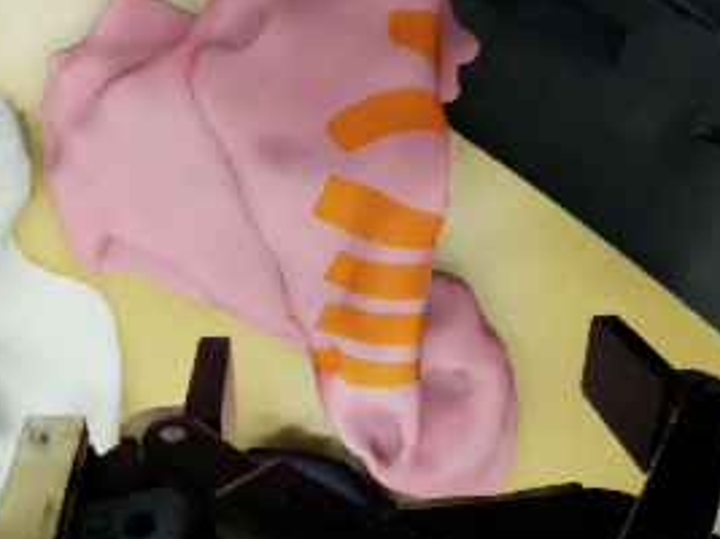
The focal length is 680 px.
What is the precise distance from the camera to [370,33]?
202mm

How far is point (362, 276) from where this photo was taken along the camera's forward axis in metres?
0.232

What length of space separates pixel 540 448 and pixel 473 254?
12.0 cm

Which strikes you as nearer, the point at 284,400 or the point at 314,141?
the point at 314,141

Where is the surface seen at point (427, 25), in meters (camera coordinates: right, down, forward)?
(0.022, -0.077, 0.206)

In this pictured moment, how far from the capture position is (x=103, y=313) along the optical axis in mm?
289

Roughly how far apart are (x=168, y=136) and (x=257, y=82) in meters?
0.050

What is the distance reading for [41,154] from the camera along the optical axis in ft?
0.864

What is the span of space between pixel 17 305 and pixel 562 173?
947 millimetres

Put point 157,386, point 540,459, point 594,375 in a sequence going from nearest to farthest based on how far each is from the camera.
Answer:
point 594,375 < point 157,386 < point 540,459

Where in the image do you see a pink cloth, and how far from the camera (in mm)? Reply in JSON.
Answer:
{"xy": [292, 130], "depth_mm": 200}

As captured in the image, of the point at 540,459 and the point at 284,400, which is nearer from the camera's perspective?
the point at 284,400

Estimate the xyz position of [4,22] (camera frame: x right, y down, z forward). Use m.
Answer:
(-0.147, -0.103, 0.242)

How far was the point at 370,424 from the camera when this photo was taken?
11.94 inches

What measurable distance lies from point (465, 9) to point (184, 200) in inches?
33.31

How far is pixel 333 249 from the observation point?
0.210 m

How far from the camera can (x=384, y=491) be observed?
34.4 centimetres

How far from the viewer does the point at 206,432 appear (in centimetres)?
10.8
